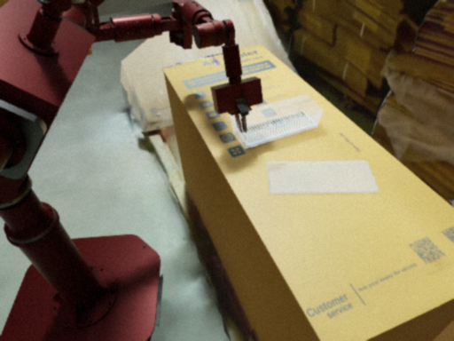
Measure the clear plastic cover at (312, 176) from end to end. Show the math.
Real size ≈ 28.9 cm
Endpoints: (267, 177), (373, 176)
Apparent size = √((373 - 267)² + (177 - 176)²) = 106 px
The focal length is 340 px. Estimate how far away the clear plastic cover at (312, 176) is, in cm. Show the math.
Distance from the camera = focal length × real size / apparent size = 340 × 28.9 / 106 = 92.7 cm
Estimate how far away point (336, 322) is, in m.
0.668
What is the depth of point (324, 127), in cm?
111.1
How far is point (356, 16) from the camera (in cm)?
203.8
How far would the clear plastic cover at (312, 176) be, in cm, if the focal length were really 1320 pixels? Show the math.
Distance from the camera = focal length × real size / apparent size = 1320 × 28.9 / 106 = 359.9 cm
